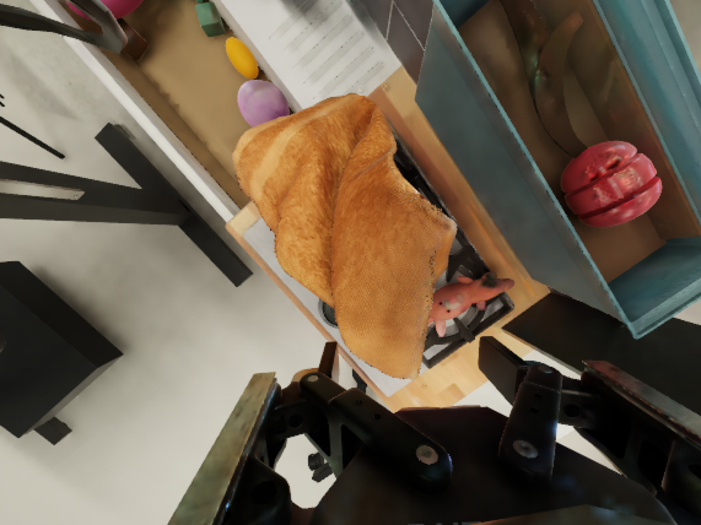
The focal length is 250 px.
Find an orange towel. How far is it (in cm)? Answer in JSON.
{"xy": [349, 236], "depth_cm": 17.2}
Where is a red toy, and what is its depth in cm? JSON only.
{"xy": [599, 174], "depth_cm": 16.2}
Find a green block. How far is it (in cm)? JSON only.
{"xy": [215, 25], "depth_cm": 33.6}
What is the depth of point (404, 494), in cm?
6.1
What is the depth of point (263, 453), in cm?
8.1
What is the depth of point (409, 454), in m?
0.065
